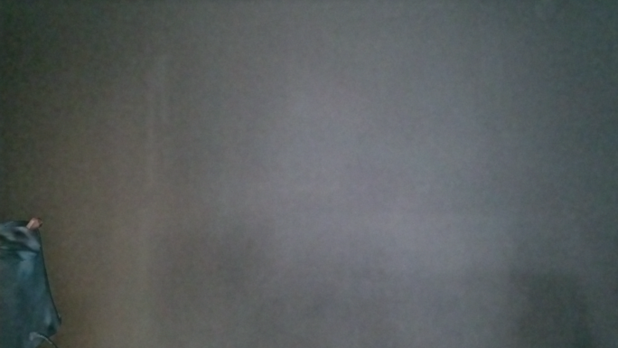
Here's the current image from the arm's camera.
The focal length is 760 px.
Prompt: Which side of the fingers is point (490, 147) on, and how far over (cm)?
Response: Roughly 2.1 cm to the right for point (490, 147).

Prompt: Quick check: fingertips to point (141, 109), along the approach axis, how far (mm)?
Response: About 31 mm.

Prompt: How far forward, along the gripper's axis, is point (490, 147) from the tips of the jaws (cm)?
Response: 2.5 cm more.

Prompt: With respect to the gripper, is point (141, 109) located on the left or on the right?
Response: Pretty sure it's left.

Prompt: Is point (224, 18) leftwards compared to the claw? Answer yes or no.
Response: yes

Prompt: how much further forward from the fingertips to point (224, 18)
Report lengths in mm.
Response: That'd be 39 mm.

